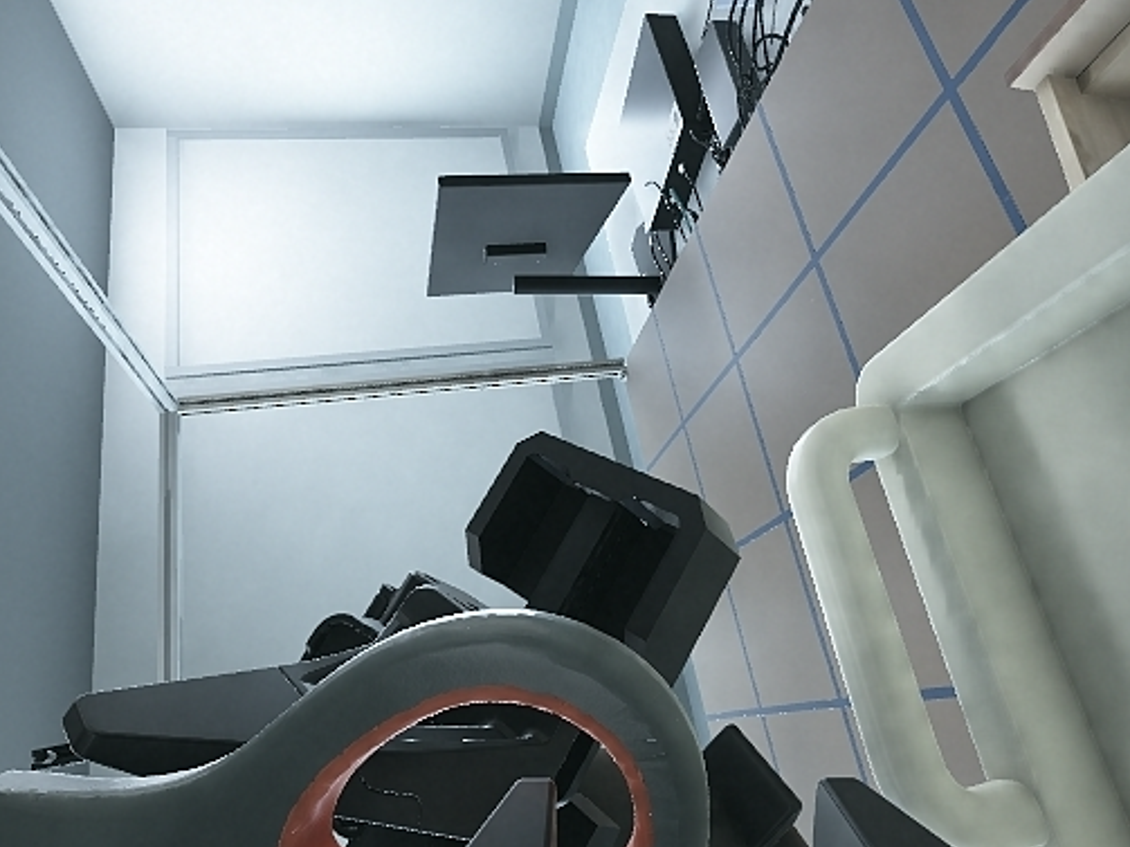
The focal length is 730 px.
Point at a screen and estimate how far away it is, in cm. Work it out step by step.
Pixel: (481, 248)
Opposite edges: (431, 229), (676, 239)
Size in the image = √((676 - 431)² + (239 - 229)²) = 245 px
True size ≈ 46.9 cm
Distance = focal length × true size / size in the image = 730 × 46.9 / 245 = 139.7 cm
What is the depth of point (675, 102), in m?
1.212
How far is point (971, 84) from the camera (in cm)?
60.7
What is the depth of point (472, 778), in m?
0.128
